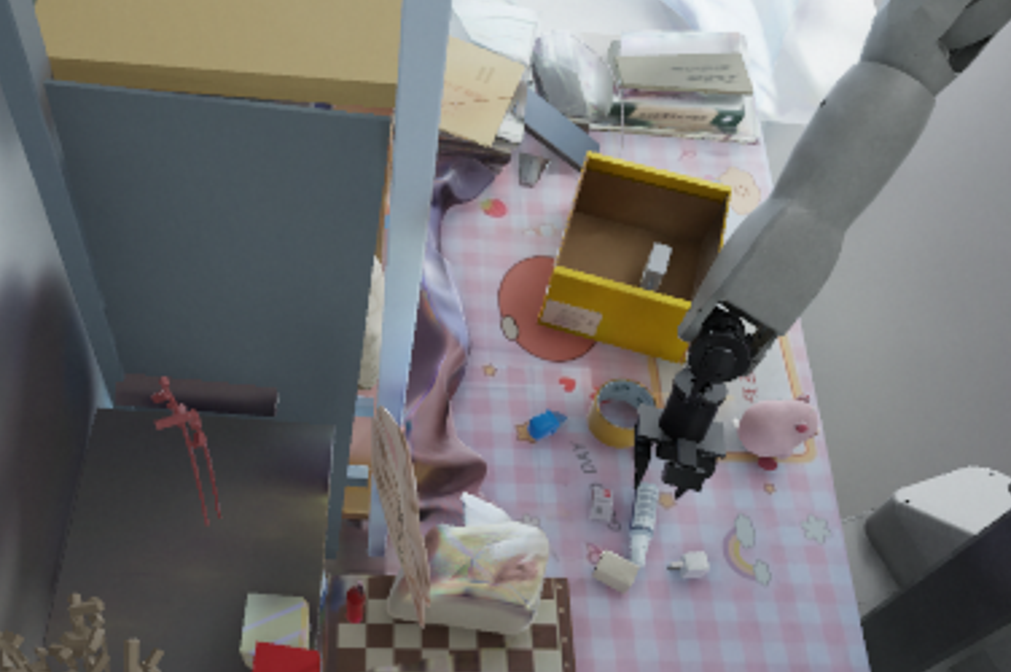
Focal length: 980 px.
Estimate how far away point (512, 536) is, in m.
1.107
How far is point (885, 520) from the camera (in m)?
1.765
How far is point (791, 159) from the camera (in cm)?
104.7
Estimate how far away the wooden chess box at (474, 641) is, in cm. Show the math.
Real span: about 28.9 cm
Edges: (322, 640), (572, 643)
Span in the image = sqrt((572 - 322)^2 + (643 - 640)^2) = 250 px
Distance from the camera = focal length * real span / span in the image = 980 * 28.9 / 250 = 113.3 cm
